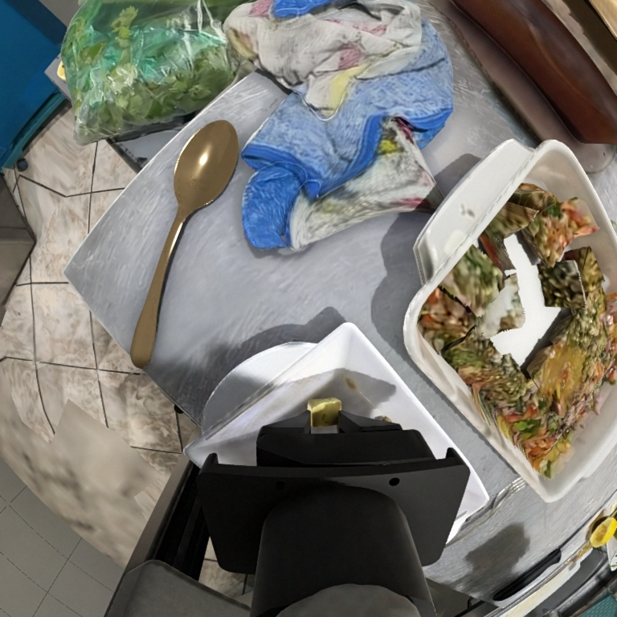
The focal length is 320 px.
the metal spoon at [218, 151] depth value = 18.7 centimeters
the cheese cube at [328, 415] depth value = 19.2 centimeters
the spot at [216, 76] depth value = 21.0 centimeters
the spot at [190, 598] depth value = 23.8 centimeters
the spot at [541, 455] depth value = 22.6 centimeters
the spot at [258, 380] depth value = 17.1 centimeters
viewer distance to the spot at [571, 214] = 17.8 centimeters
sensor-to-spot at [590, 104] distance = 14.6 centimeters
